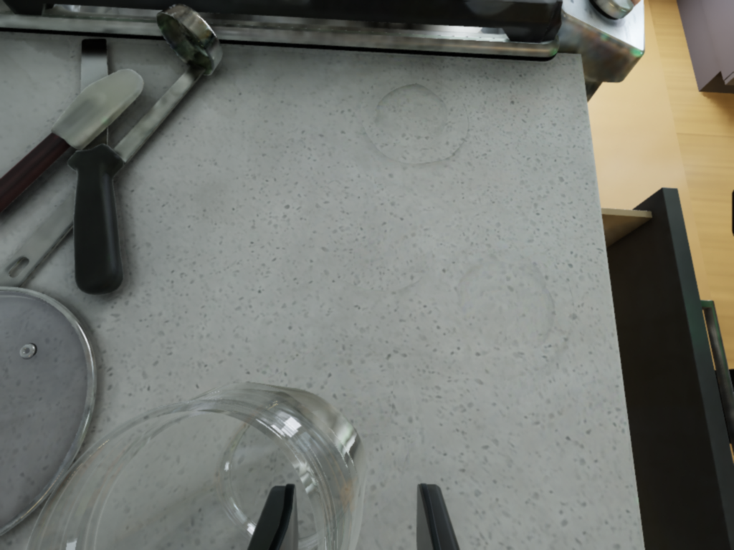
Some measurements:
Prompt: From fingertips to the spatula seen at (94, 108), what's the distance?
Response: ~38.5 cm

Prompt: left/right + up/down from the tool axis to the surface at (332, 170)
Response: left 2.6 cm / up 14.0 cm

Prompt: How far is the steel scoop seen at (203, 46) from the tool's pointing line, up or down, in the wrist camera image?
Response: up 24.5 cm

